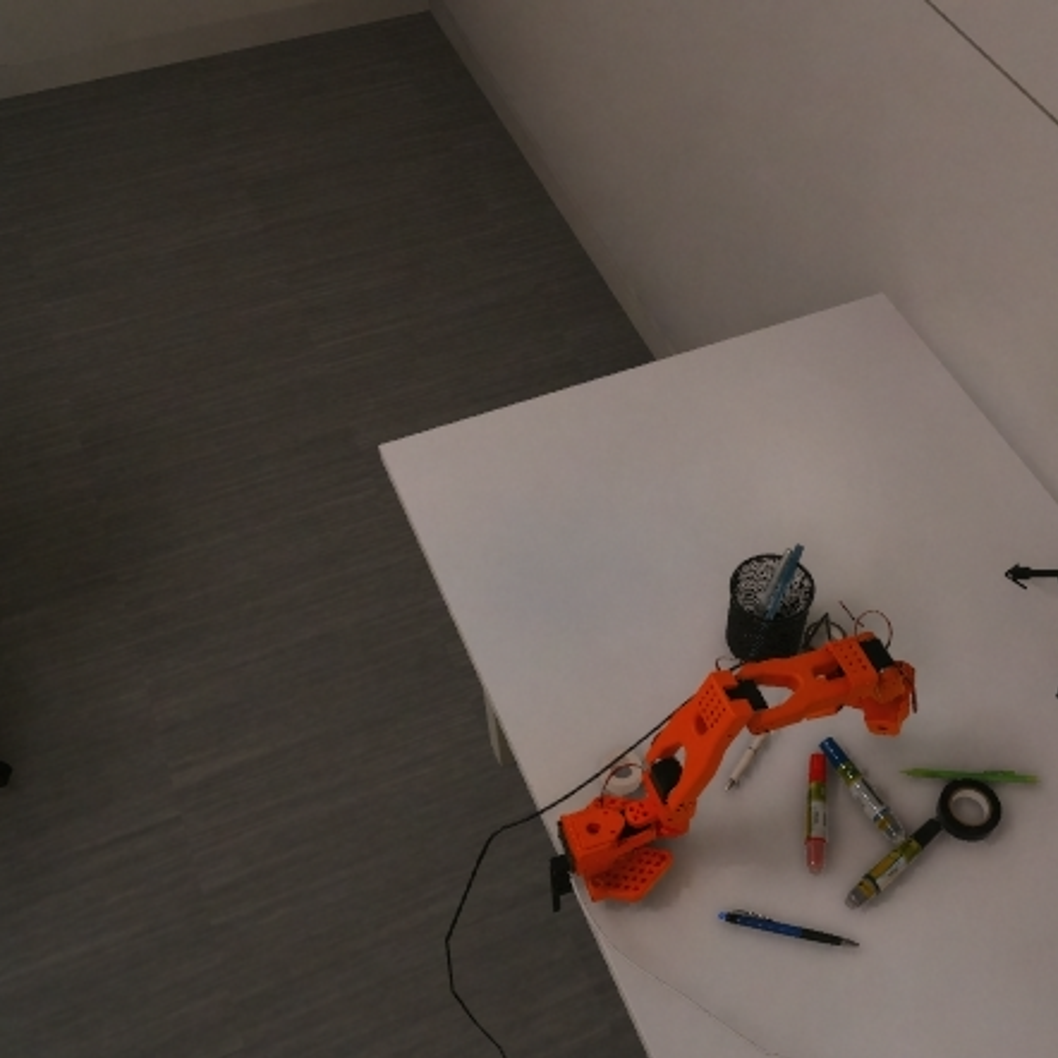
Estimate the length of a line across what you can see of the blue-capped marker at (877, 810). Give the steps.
Real size ≈ 9.7 cm
Endpoints: (842, 766), (902, 840)
Size in pixels = √((902 − 842)² + (840 − 766)²) = 95 px
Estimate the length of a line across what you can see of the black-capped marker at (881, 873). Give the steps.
Real size ≈ 9.9 cm
Endpoints: (848, 907), (915, 840)
Size in pixels = √((915 − 848)² + (907 − 840)²) = 95 px
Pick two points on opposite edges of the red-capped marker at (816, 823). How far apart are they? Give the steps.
Real size ≈ 10.0 cm
Endpoints: (816, 780), (816, 875)
Size in pixels = 875 − 780 = 95 px
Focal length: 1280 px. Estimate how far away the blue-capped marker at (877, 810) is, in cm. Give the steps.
Depth = focal length × real size / size in pixels = 1280 × 9.7 / 95 = 130.7 cm
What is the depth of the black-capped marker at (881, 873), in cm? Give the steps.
Depth = focal length × real size / size in pixels = 1280 × 9.9 / 95 = 133.4 cm
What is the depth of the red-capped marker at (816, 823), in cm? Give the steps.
Depth = focal length × real size / size in pixels = 1280 × 10.0 / 95 = 134.7 cm
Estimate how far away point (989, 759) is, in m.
1.368
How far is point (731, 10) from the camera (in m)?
1.946
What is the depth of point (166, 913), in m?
1.983
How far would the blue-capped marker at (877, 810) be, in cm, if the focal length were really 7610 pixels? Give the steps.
Depth = focal length × real size / size in pixels = 7610 × 9.7 / 95 = 777.0 cm
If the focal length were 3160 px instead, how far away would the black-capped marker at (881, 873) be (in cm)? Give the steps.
Depth = focal length × real size / size in pixels = 3160 × 9.9 / 95 = 329.3 cm
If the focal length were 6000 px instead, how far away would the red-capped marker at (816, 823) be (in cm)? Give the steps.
Depth = focal length × real size / size in pixels = 6000 × 10.0 / 95 = 631.6 cm
